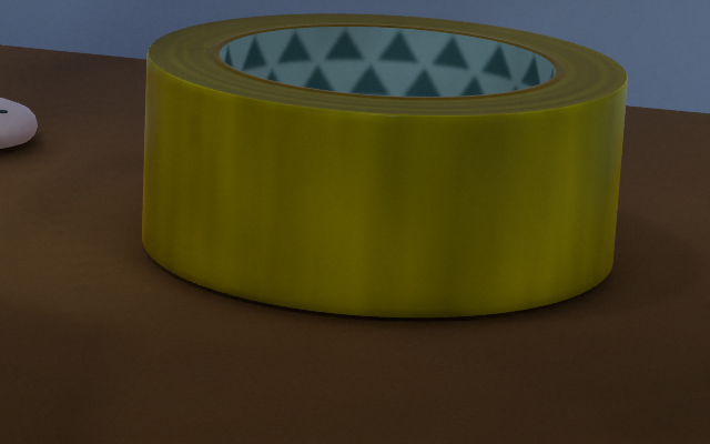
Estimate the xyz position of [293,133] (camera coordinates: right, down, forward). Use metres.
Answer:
(-0.013, -0.018, 0.508)

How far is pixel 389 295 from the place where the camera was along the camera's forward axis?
1.686ft

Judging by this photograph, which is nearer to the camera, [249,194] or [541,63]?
[249,194]

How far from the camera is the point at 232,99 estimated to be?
1.687 feet

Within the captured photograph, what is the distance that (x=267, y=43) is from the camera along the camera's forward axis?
0.581 metres

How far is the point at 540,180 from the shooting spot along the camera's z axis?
1.701 feet

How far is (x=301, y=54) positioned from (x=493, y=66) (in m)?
0.046

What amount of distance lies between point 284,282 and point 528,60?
9.4cm

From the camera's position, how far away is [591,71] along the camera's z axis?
1.819 feet

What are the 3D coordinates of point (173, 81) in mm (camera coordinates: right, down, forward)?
(-39, -30, 528)

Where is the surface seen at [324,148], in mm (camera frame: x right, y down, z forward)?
(-6, -15, 507)

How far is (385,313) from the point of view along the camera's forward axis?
515mm

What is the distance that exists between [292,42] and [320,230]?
0.087 meters

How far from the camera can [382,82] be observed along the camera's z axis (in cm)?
59.6

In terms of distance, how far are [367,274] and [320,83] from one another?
9.2 centimetres

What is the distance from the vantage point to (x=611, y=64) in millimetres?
563

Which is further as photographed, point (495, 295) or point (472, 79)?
point (472, 79)

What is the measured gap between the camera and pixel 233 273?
52.3 centimetres

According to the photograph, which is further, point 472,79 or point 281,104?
point 472,79

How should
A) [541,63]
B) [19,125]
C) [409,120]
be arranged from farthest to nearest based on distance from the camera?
1. [19,125]
2. [541,63]
3. [409,120]

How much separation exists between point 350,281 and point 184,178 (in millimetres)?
44

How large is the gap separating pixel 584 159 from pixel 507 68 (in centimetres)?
6.0

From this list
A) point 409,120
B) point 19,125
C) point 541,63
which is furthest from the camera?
point 19,125
